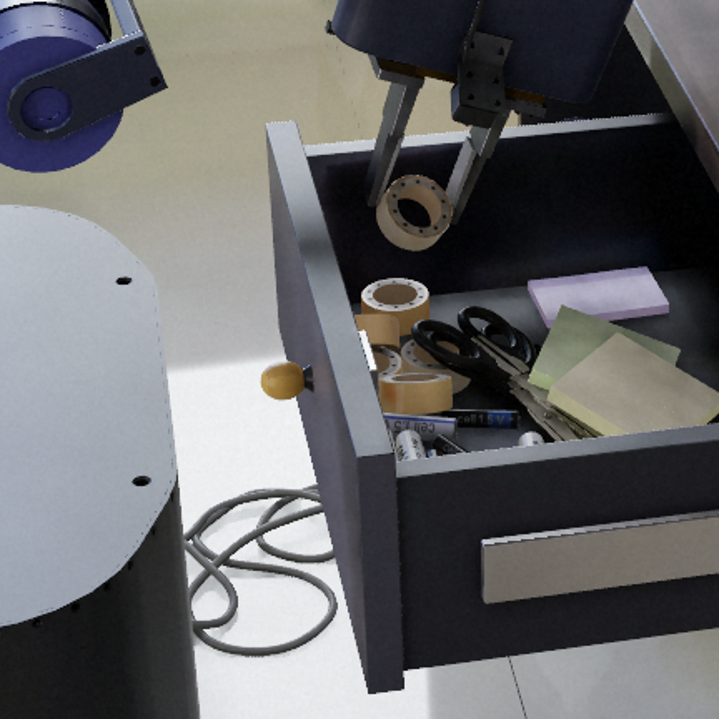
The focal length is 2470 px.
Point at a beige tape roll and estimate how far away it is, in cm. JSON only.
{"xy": [390, 223], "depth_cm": 143.0}
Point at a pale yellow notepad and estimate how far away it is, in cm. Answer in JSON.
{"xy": [661, 400], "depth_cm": 139.7}
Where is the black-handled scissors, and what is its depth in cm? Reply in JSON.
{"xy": [493, 360], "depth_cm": 141.3}
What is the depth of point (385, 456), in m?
1.162
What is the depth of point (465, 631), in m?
1.228
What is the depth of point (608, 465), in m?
1.198
